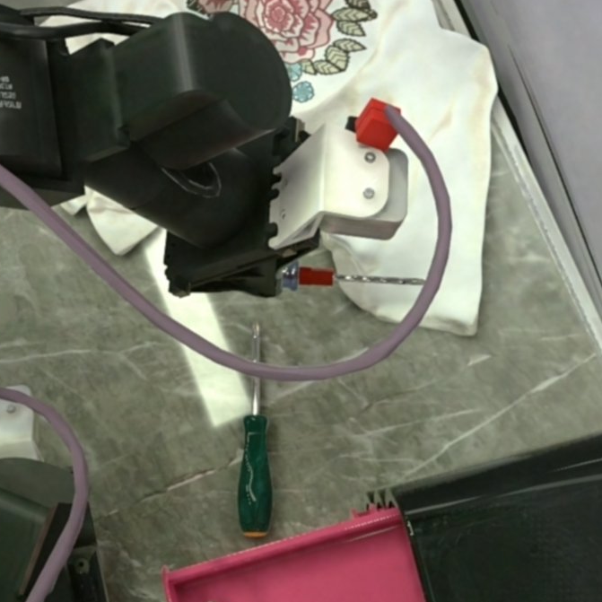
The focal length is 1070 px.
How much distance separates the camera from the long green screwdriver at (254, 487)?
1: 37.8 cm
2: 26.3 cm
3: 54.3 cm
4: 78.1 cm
4: 78.1 cm
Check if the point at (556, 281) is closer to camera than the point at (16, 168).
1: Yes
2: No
2: No
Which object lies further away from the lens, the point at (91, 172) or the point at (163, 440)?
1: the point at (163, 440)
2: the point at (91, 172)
1: the point at (163, 440)
